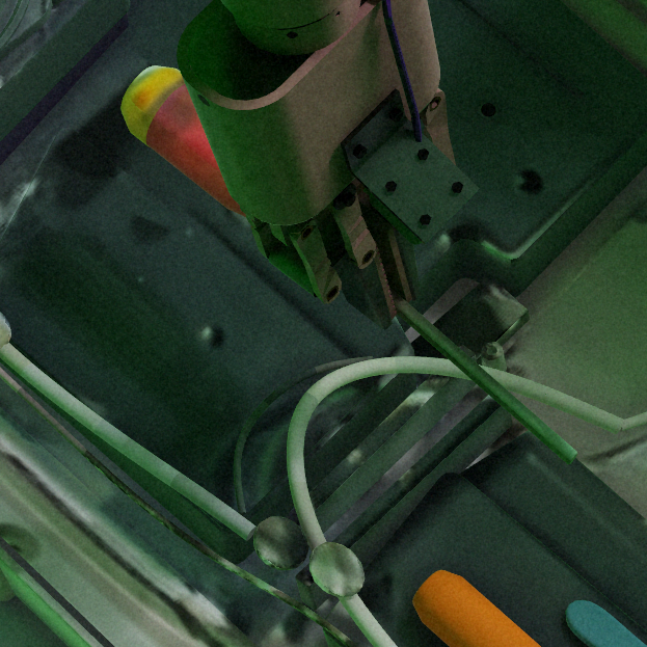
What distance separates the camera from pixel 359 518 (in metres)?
1.397

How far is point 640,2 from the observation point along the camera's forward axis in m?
1.486

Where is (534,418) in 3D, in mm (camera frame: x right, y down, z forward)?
(77, 35, 1333)

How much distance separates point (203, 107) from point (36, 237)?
275mm

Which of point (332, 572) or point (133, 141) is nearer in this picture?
point (332, 572)

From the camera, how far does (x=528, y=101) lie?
4.811 feet

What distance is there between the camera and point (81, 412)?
1394 millimetres

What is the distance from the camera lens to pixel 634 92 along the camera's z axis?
4.816 feet

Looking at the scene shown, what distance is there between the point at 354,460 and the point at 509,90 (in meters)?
0.171

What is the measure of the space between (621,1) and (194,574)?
0.975 feet

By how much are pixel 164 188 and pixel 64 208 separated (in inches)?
1.59

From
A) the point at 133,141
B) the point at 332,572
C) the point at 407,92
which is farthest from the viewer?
the point at 133,141

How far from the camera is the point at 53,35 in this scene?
4.647 ft

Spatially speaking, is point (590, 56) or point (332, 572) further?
point (590, 56)

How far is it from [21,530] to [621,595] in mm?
232

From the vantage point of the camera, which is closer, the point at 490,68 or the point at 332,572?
the point at 332,572

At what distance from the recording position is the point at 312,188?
121.6 cm

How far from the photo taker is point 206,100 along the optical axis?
3.832 ft

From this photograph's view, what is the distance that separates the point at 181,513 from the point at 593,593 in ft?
0.540

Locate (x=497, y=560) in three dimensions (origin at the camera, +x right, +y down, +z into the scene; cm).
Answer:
(6.7, 9.1, 140.0)

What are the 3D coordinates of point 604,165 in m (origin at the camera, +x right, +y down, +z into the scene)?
(0.112, -0.063, 1.456)

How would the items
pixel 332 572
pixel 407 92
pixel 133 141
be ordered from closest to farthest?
pixel 407 92 → pixel 332 572 → pixel 133 141

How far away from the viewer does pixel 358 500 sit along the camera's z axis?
1.440m
